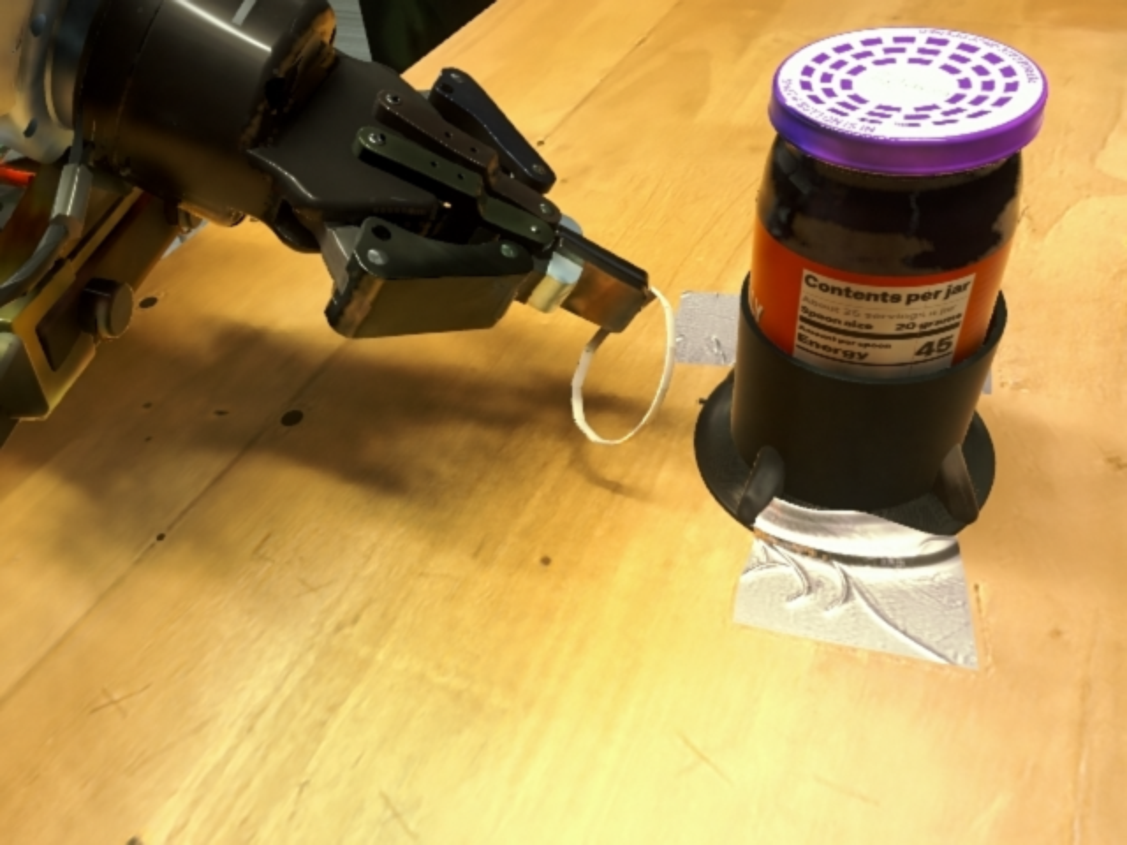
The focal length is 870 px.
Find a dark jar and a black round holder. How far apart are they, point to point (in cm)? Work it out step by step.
Dark jar: at (891, 257), depth ≈ 21.9 cm
Black round holder: at (856, 451), depth ≈ 26.3 cm
Gap across the image ≈ 5.1 cm
Depth gap = 26.3 - 21.9 = 4.4 cm
Total distance = sqrt(gap across the image^2 + depth gap^2) = sqrt(5.1^2 + 4.4^2) = 6.7 cm
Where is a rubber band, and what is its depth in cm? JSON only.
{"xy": [664, 382], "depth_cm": 28.2}
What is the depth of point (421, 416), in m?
0.351
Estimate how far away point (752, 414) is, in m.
0.284
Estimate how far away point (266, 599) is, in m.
0.296
